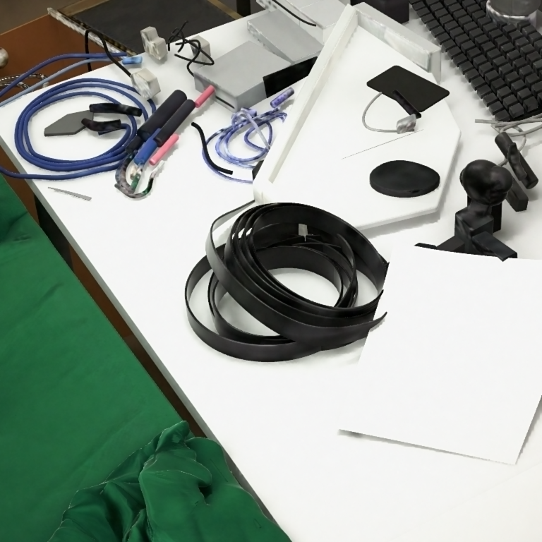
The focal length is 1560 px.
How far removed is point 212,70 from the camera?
2159 millimetres

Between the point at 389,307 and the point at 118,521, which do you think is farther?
the point at 389,307

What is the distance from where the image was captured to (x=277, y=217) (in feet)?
6.014

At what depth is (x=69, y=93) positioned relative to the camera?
217.7 cm

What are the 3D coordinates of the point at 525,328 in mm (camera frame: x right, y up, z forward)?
(282, -64, 1726)

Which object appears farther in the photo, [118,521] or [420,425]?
[420,425]

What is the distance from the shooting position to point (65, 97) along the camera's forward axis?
217.5 cm

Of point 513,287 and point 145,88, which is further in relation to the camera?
point 145,88

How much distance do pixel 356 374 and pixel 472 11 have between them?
2.487 feet

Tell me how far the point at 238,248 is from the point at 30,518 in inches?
15.48

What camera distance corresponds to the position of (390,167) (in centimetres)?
195.7

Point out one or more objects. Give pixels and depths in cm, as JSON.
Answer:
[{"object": "purple cable", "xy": [255, 118], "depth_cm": 210.0}, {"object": "blue cable", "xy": [62, 166], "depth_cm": 204.7}, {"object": "white paper sheet", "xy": [461, 323], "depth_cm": 174.5}, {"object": "black coiled band", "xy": [276, 222], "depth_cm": 184.0}]

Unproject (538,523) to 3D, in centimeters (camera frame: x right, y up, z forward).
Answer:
(26.7, -25.2, 155.2)

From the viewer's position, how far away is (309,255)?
184.9 cm

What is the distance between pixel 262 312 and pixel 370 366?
13.4 cm

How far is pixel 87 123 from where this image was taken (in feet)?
6.919

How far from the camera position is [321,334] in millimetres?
1717

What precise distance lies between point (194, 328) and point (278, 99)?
449mm
